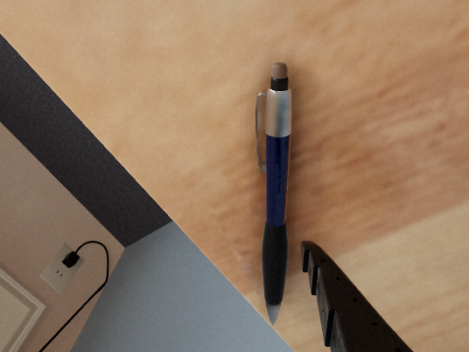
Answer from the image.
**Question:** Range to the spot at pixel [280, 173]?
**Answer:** ~166 mm

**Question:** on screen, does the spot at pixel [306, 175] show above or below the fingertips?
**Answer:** above

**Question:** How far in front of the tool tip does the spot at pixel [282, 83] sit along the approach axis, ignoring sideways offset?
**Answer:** ~20 mm

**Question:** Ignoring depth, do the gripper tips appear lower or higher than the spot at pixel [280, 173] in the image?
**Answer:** lower

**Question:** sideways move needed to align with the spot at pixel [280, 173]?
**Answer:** 8 mm right

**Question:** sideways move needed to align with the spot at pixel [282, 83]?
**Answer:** 8 mm right

